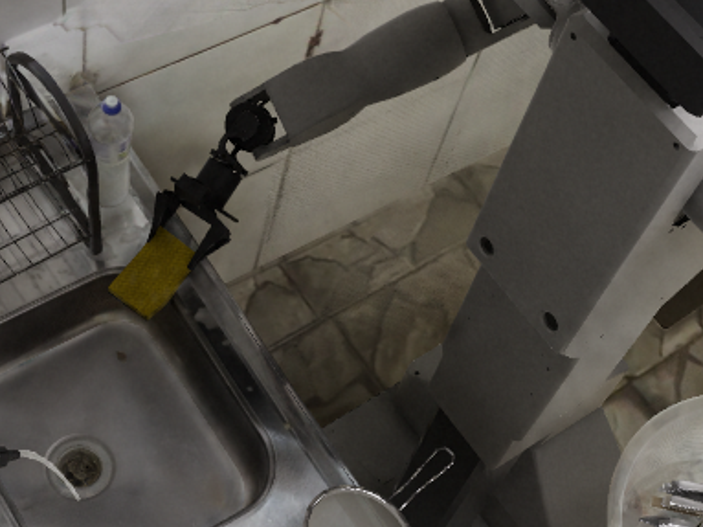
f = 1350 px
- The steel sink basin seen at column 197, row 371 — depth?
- It's roughly 1.96 m from the lens.
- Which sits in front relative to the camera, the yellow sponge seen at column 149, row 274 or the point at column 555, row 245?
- The point at column 555, row 245, I think.
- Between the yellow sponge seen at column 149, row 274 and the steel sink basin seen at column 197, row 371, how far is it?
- roughly 0.16 m
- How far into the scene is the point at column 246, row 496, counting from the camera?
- Its depth is about 1.91 m.
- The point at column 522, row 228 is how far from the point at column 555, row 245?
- Approximately 0.05 m.
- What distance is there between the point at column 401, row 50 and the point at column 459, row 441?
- roughly 0.62 m
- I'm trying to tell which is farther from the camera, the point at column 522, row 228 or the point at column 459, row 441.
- The point at column 459, row 441 is more distant.
